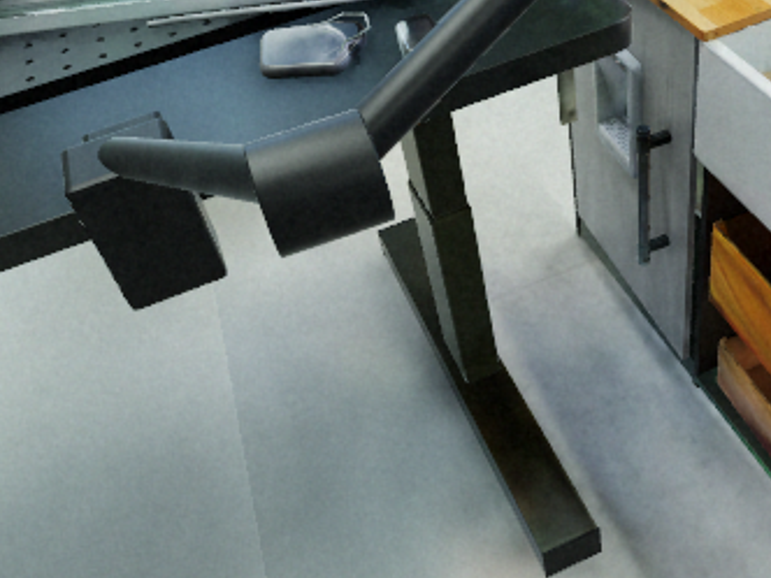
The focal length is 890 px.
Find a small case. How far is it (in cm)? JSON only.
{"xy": [333, 47], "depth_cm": 61.4}
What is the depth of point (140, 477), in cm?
122.7
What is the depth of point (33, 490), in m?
1.233
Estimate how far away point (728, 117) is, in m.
0.851
